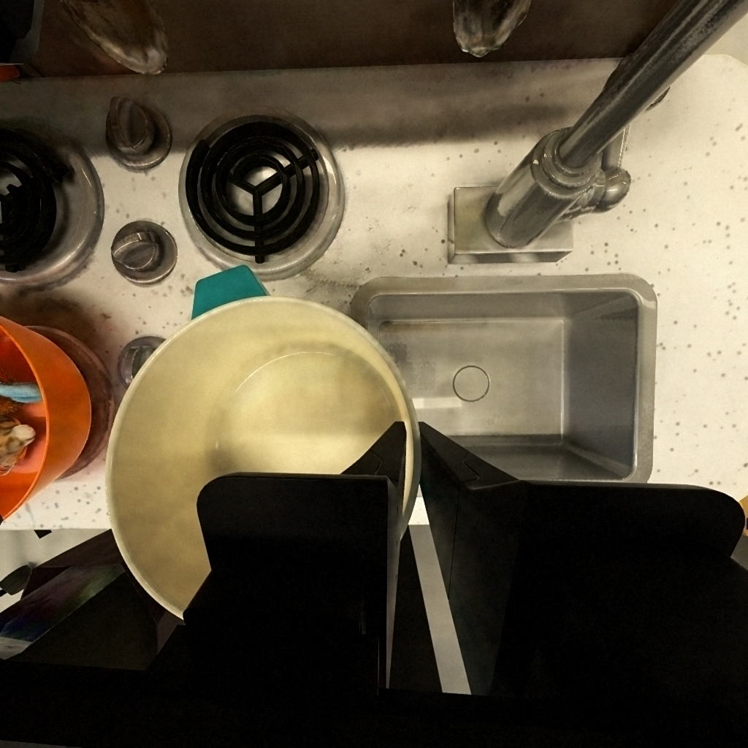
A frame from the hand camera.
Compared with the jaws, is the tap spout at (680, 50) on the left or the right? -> right
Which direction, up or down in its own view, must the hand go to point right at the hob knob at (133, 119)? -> up
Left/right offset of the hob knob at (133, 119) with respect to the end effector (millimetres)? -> left: 209 millimetres
